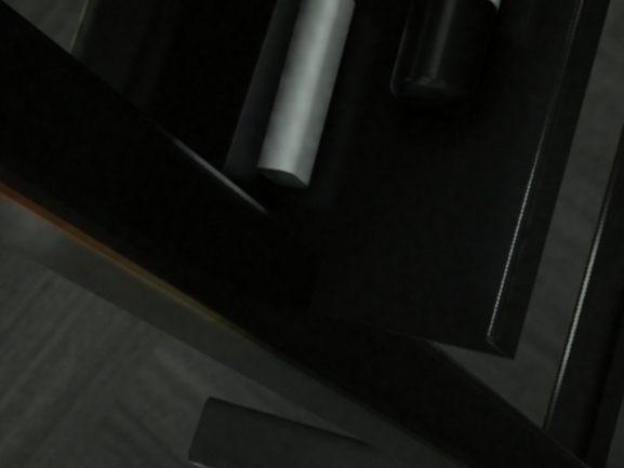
<question>Compute the depth of the marker @ (450, 51) in camera coordinates.</question>
<answer>~340 mm</answer>
<question>depth of point (144, 237)</question>
<answer>~287 mm</answer>
<question>How far into the scene is the small silver-grey rod @ (323, 31), counting from the camera?</question>
<answer>~359 mm</answer>
<question>How far back from the lens is point (535, 50)?</question>
<answer>~352 mm</answer>
<question>How far off is point (176, 432) from whoever took this picture?</question>
<answer>~993 mm</answer>
<question>How distant is point (334, 321) from the small silver-grey rod @ (323, 31)?</question>
<answer>~62 mm</answer>
<question>Estimate depth: point (189, 291).</question>
<answer>~309 mm</answer>
<question>how far away is point (334, 321) from the camera in this shot</question>
<answer>~367 mm</answer>
